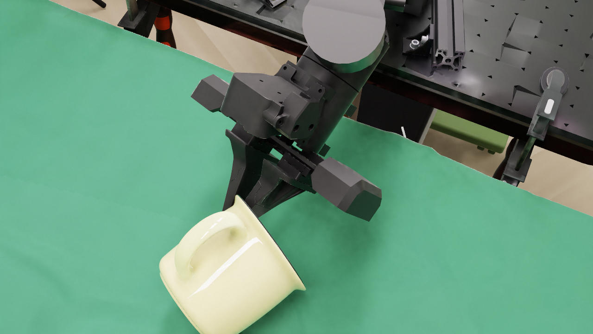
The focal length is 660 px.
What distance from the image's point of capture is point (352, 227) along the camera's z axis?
0.638 metres

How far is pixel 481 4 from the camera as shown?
2.605 feet

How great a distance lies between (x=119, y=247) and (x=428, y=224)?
0.298m

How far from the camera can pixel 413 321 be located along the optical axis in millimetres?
580

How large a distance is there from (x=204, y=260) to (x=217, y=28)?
1491mm

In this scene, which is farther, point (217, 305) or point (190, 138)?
point (190, 138)

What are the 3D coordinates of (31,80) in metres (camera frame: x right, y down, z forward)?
(-0.298, -0.097, 0.739)

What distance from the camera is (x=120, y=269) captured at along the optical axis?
601 millimetres

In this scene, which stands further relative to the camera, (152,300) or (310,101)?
(152,300)

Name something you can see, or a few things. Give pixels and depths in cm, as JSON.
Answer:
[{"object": "yellow mug", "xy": [242, 260], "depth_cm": 49.8}]

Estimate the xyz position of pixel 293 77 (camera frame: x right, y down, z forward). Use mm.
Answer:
(-2, -72, 534)

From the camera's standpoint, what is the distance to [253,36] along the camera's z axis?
77.6cm

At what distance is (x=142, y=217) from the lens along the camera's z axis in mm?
637

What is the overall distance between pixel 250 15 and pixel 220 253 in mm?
353

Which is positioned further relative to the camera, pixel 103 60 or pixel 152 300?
pixel 103 60

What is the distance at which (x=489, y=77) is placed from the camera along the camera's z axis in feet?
2.371

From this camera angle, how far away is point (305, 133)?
490 millimetres

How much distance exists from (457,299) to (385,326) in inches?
2.87
